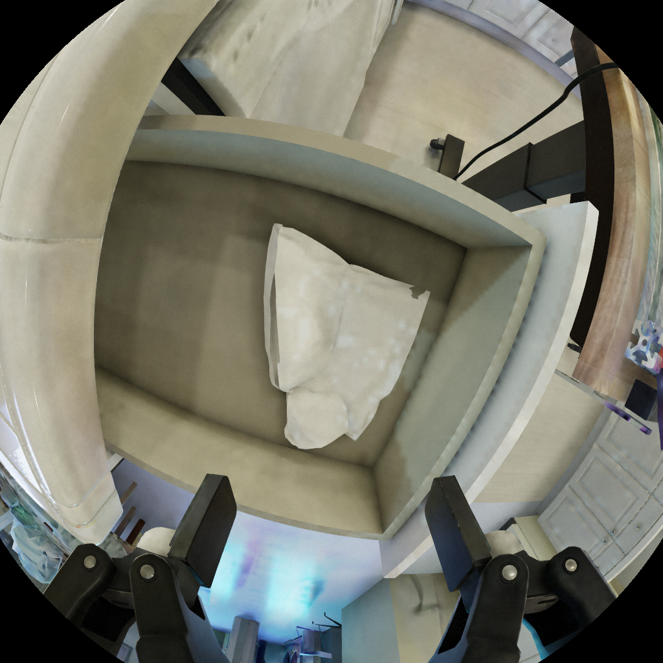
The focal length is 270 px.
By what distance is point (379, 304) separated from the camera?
22.6 centimetres

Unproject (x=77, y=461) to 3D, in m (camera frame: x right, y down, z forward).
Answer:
(-0.152, 0.078, 0.096)

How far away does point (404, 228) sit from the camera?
21.5 centimetres

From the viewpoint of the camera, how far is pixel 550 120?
715 mm

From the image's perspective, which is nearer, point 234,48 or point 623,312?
point 234,48

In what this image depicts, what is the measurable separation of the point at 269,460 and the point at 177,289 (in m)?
0.191

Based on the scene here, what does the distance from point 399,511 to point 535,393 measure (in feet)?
0.463

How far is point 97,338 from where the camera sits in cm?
24.4

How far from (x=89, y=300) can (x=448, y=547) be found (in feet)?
0.597

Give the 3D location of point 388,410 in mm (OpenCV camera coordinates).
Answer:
(57, 80, 259)

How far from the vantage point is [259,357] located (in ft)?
0.806

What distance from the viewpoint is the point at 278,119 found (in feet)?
0.782

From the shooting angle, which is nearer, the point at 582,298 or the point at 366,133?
the point at 582,298

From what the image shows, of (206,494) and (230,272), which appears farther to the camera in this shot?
(230,272)

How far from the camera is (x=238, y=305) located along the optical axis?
0.234 metres

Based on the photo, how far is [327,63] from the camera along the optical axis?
0.269 meters

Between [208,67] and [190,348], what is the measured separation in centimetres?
24.3
